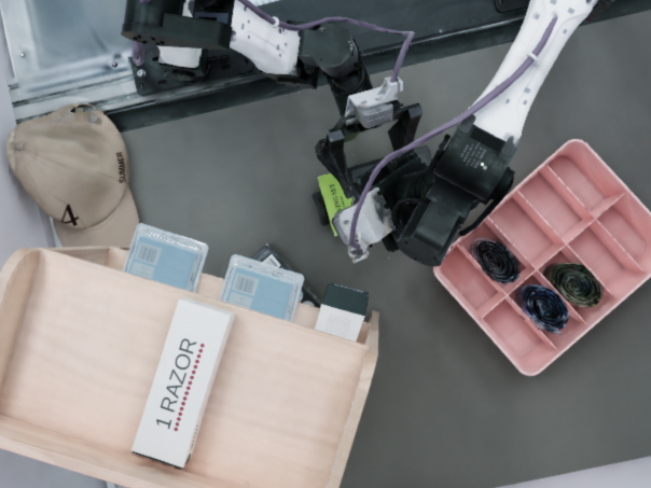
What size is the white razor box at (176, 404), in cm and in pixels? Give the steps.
Physical size ≈ 17.0 cm
Edge pixels: (159, 460), (207, 305)
Size in the image = √((207 - 159)² + (460 - 305)²) = 162 px
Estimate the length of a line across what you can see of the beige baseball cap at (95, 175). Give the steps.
Physical size ≈ 16.2 cm
Edge pixels: (33, 201), (129, 162)
Size in the image = √((129 - 33)² + (201 - 162)²) = 104 px
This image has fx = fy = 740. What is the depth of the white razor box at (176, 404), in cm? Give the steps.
Distance from the camera = focal length × physical size / size in the image = 740 × 17.0 / 162 = 77.7 cm
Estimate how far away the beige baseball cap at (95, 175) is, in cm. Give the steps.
Distance from the camera = focal length × physical size / size in the image = 740 × 16.2 / 104 = 115.3 cm
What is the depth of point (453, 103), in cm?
121.8
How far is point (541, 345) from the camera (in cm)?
119.5
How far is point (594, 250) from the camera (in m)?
1.205
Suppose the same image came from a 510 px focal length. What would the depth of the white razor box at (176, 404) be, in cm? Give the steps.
Distance from the camera = focal length × physical size / size in the image = 510 × 17.0 / 162 = 53.5 cm
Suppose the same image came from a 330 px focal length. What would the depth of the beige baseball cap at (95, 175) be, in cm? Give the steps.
Distance from the camera = focal length × physical size / size in the image = 330 × 16.2 / 104 = 51.4 cm
